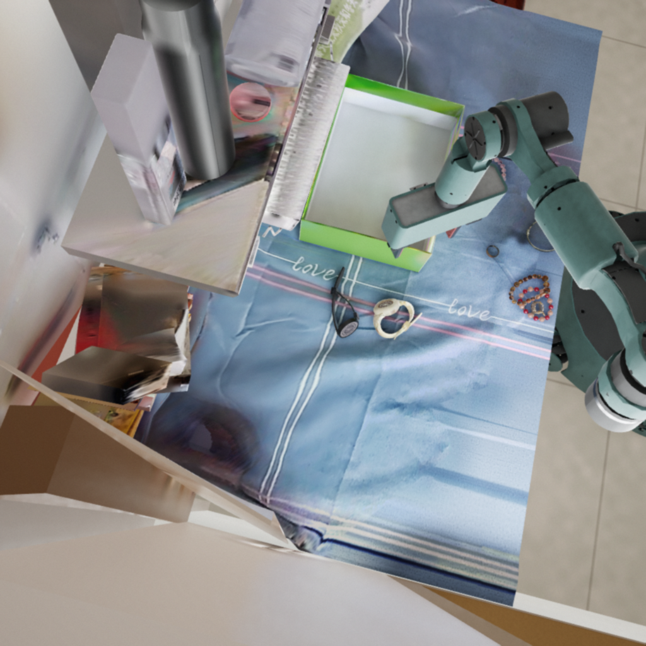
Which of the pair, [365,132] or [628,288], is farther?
[365,132]

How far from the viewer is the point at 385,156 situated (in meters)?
1.099

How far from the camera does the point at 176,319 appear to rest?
88.1cm

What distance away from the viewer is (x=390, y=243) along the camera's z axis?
0.863m

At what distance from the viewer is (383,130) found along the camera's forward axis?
1.113 meters

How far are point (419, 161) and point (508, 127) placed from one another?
445 millimetres

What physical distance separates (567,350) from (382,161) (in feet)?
2.732

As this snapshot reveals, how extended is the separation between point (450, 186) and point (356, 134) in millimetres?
398

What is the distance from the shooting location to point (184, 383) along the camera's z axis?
2.742ft

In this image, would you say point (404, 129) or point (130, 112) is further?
point (404, 129)

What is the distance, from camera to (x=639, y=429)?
5.625ft

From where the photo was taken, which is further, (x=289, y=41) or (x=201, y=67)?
(x=289, y=41)

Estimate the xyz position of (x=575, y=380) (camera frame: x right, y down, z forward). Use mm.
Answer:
(670, 153, 1704)

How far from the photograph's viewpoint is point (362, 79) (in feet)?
3.461

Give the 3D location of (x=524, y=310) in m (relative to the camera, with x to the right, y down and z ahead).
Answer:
(0.326, -0.020, 1.036)

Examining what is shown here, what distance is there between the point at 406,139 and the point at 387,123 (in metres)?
0.045

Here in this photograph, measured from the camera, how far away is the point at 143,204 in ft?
2.376
